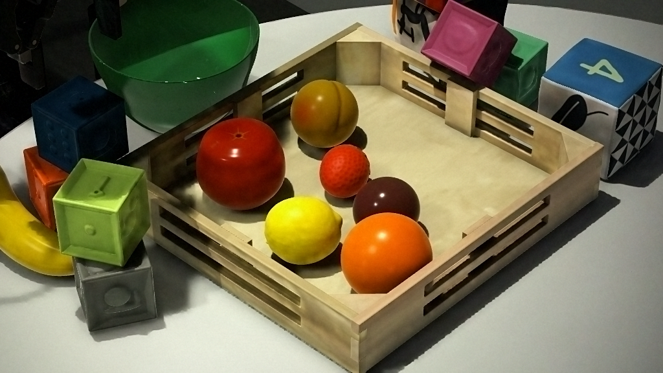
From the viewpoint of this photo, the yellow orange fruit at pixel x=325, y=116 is 1.4 m away.
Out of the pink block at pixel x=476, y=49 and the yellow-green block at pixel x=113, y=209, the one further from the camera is the pink block.
